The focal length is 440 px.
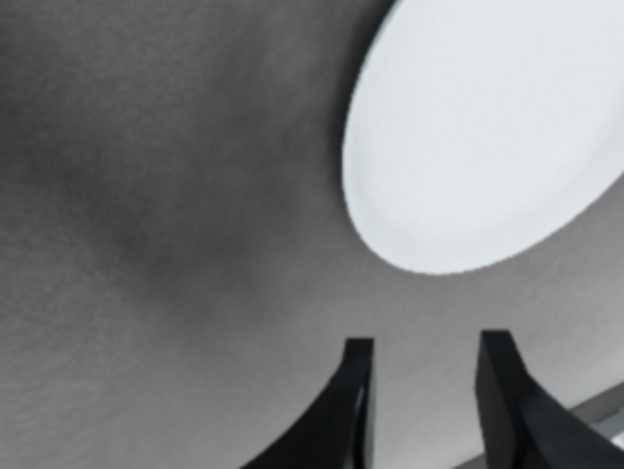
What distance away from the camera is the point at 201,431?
0.336m

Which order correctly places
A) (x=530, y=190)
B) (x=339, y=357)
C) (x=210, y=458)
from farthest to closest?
(x=210, y=458) > (x=339, y=357) > (x=530, y=190)

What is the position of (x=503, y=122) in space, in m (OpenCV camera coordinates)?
(0.099, -0.056, 0.215)

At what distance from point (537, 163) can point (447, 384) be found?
0.285m

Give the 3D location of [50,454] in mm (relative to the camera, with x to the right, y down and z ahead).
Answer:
(-150, 134, 293)

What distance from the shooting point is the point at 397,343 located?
345 millimetres

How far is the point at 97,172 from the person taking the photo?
18.2 centimetres

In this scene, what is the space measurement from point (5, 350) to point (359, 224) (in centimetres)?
16.7

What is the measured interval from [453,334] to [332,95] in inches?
10.26

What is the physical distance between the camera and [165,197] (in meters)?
0.196

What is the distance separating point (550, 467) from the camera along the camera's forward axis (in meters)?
0.066

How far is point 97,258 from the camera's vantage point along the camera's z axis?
20.7 centimetres

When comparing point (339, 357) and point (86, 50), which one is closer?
point (86, 50)

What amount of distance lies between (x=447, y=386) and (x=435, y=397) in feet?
0.071

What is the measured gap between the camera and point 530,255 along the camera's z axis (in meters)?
0.320

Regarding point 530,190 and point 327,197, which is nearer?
point 327,197

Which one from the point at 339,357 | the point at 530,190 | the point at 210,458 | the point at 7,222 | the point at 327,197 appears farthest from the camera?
the point at 210,458

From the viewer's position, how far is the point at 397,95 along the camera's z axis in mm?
189

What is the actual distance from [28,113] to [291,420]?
0.972 feet

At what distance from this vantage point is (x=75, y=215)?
191 mm

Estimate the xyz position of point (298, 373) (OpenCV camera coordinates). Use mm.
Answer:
(-5, 102, 325)

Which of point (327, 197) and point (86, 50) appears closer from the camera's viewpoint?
point (86, 50)

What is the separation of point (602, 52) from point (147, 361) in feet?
0.944
